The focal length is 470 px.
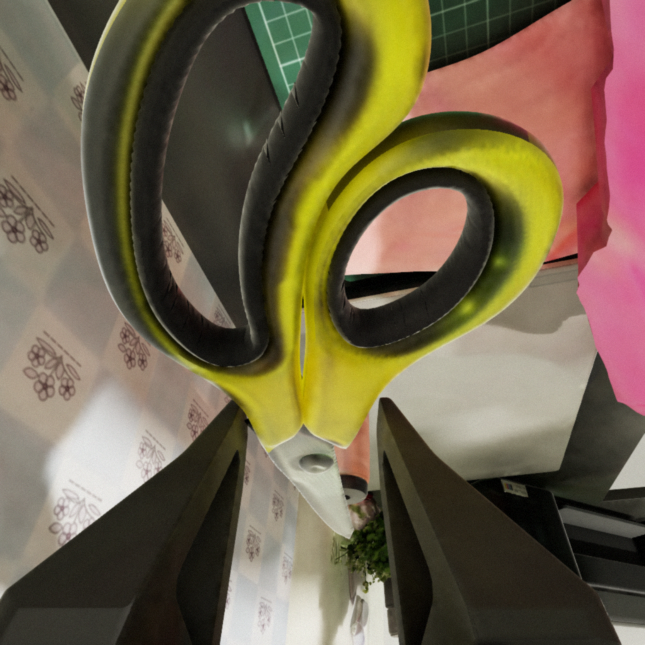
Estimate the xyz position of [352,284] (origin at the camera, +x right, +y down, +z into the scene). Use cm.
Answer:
(2.3, -2.9, 36.1)

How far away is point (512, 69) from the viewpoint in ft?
0.736

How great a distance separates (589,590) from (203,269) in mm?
317

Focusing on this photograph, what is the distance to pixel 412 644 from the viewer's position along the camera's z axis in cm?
10.5

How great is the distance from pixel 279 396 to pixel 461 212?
199 mm

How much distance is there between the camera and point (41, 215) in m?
0.196

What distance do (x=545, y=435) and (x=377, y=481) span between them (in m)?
0.209

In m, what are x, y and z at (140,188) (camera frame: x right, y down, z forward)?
(-0.026, -0.019, 0.067)

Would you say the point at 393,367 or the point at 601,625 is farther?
the point at 393,367

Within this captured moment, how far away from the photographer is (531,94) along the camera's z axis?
0.228 m

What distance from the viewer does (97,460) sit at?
213 mm

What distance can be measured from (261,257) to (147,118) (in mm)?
28

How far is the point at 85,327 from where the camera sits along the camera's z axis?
0.701ft

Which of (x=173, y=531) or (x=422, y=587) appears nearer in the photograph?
(x=173, y=531)

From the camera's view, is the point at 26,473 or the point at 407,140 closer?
the point at 407,140

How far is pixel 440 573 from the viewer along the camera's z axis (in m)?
0.075

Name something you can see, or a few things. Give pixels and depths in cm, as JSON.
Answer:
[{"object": "yellow handled scissors", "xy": [289, 241], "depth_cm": 7.6}]

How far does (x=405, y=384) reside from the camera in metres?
0.431
